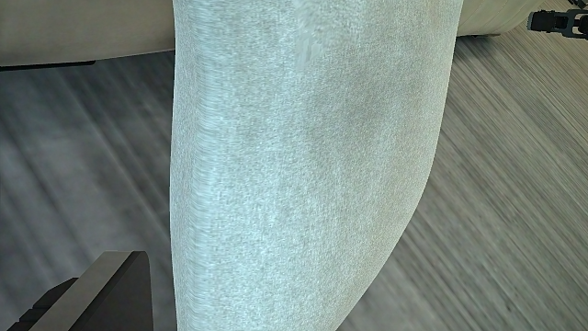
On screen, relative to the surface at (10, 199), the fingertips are lower.
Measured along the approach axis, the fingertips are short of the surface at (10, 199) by 28.6 centimetres.
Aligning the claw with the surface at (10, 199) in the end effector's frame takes 23.2 centimetres left and 6.4 centimetres down.
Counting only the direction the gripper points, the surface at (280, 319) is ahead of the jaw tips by 18.2 centimetres.
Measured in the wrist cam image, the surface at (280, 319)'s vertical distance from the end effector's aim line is 10.7 centimetres down.
